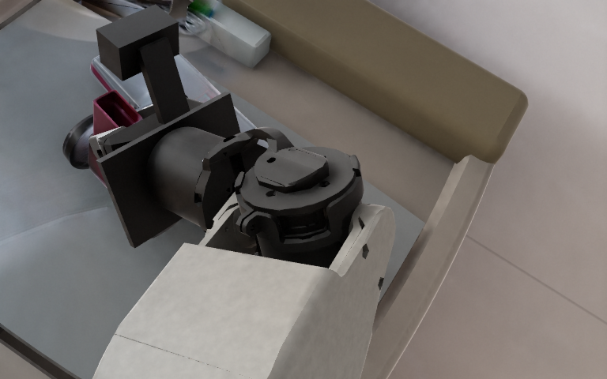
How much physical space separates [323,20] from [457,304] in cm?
65.5

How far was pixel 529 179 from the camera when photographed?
942 mm

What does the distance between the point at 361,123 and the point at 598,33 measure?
27.7 cm

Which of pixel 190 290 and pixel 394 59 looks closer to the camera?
pixel 190 290

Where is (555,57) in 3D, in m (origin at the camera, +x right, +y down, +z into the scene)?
(0.293, -0.154, 0.799)

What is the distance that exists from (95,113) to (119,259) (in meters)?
0.144

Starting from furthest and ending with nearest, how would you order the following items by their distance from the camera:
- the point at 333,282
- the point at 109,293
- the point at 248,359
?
1. the point at 109,293
2. the point at 333,282
3. the point at 248,359

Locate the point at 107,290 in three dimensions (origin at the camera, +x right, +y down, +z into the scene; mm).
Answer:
(-165, 85, 575)

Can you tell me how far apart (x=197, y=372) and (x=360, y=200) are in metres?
0.121

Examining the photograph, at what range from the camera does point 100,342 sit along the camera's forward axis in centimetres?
56.7

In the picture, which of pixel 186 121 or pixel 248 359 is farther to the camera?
pixel 186 121

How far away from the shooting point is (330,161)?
0.363 metres

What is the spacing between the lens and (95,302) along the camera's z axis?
57.3cm

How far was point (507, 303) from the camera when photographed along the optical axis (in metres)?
1.146

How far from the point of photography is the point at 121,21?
15.78 inches

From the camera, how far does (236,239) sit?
379 mm

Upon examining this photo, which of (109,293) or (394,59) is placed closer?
(109,293)

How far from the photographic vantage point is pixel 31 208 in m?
0.591

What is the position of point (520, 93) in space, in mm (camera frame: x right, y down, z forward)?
(242, -107, 765)

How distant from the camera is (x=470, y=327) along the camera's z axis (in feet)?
4.082

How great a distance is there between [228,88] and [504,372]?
836 millimetres

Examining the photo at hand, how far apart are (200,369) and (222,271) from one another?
53 millimetres

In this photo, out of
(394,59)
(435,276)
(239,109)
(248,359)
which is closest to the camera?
(248,359)
